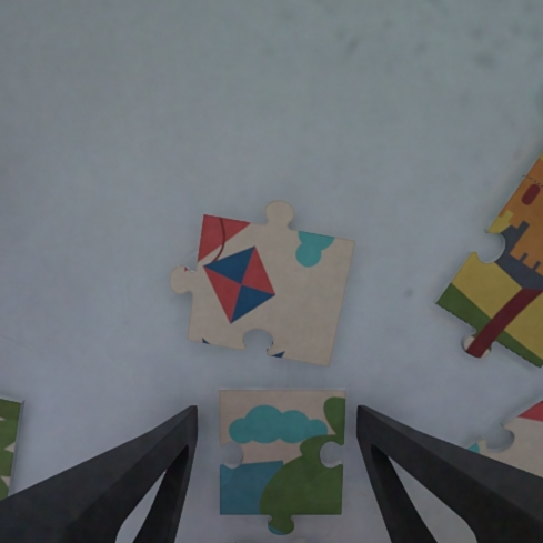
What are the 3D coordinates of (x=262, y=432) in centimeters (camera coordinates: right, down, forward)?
(-0.5, 6.5, 11.5)

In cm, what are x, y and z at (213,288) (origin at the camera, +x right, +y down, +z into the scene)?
(-2.3, 0.6, 10.5)

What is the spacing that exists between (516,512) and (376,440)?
52mm

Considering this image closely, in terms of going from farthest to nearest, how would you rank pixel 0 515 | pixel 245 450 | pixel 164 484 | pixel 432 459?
pixel 245 450
pixel 164 484
pixel 432 459
pixel 0 515

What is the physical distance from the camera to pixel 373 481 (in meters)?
0.102

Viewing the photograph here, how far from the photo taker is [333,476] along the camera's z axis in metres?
0.120

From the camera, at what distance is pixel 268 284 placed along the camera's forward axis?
0.106 meters

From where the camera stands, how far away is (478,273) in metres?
0.108

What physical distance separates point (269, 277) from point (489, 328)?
88 mm

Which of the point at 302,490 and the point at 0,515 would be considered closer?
the point at 0,515

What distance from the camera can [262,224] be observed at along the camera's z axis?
10.2 centimetres

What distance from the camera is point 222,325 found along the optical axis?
0.353 feet

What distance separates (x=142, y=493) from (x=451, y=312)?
11.6cm

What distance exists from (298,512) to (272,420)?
4.4cm

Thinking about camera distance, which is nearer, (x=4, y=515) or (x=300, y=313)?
(x=4, y=515)

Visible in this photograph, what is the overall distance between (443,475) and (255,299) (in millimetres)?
71

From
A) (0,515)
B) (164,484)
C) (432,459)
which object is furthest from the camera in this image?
(164,484)

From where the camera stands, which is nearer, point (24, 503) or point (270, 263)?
point (24, 503)

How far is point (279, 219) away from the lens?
4.02 inches

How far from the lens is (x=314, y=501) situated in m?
0.121

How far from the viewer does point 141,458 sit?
6.5cm

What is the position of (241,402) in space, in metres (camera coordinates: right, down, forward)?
(-0.013, 0.052, 0.113)

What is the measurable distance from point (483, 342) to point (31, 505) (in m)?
0.141
